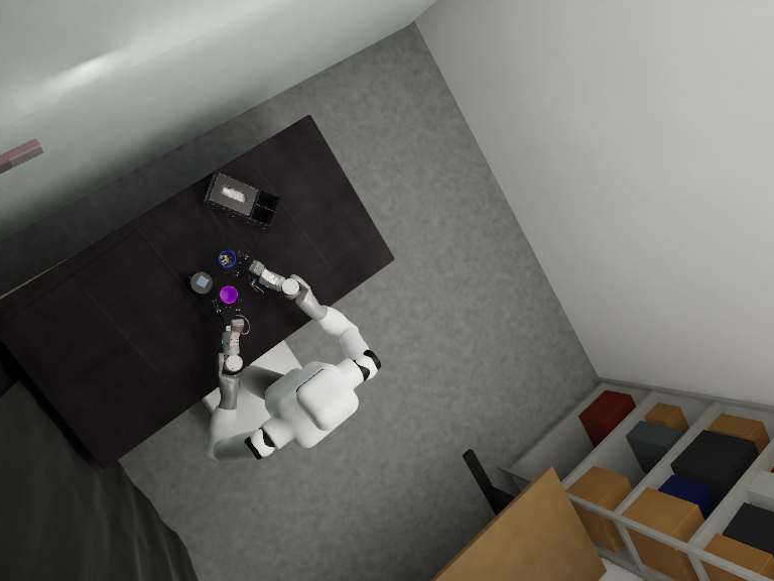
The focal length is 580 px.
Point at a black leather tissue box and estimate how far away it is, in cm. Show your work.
Pixel: (264, 212)
Edges: (208, 186), (275, 213)
Size in pixels = √((275 - 208)² + (213 - 186)²) = 72 px
Real size ≈ 27.1 cm
Distance from the camera = focal length × real size / size in pixels = 580 × 27.1 / 72 = 218.3 cm
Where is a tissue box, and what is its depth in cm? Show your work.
Pixel: (249, 202)
Edges: (213, 186), (253, 202)
Size in pixels = √((253 - 213)² + (202 - 186)²) = 43 px
Real size ≈ 16.0 cm
Distance from the camera = focal length × real size / size in pixels = 580 × 16.0 / 43 = 215.8 cm
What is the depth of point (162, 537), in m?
2.537
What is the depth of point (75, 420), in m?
2.072
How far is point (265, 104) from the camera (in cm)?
314.9
